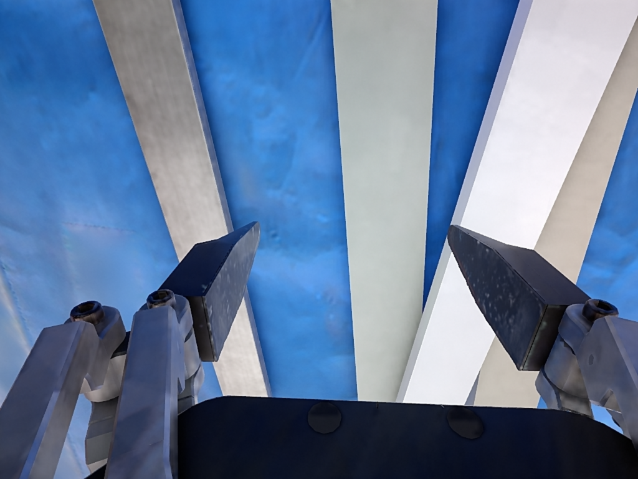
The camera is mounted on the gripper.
State the up/down offset of the long grey metal bar near [142, 37] from the gripper's pointing line in the tool frame. Round it.
Answer:
7 cm up in the wrist view.
Give the straight-line distance between pixel [526, 135] and the tool tip. Round it.
Answer:
Distance is 10 cm.
How much higher or lower than the tool line is pixel [334, 36], as seen by the wrist camera? Round it.
Answer:
That's 7 cm up, gripper frame.
If the gripper moves 9.8 cm in the direction it points, is it still short of the long grey metal bar near [142, 37], or not?
Answer:
No
